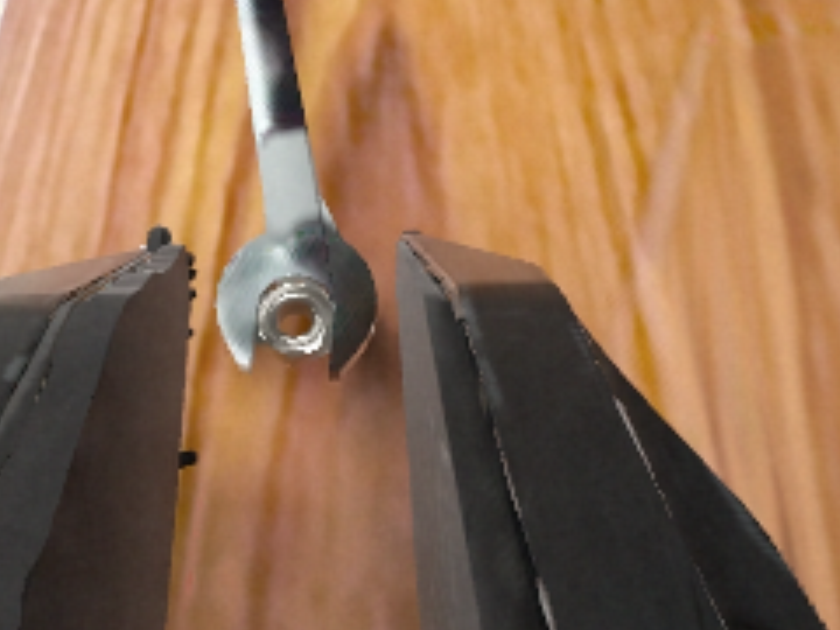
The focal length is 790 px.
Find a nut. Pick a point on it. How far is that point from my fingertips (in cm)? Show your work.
Where the fingertips would meet: at (284, 258), depth ≈ 8.0 cm
Nut: at (292, 299), depth ≈ 9.3 cm
Ahead = object depth - fingertip depth = 9.3 - 8.0 = 1.3 cm
Right of the fingertips ≈ 0.0 cm
Down from the fingertips ≈ 0.6 cm
Distance = √(ahead² + right² + down²) = √(1.3² + 0.0² + 0.6²) = 1.4 cm
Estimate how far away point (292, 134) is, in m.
0.105
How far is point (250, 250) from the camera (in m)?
0.096
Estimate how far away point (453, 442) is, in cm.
3.8
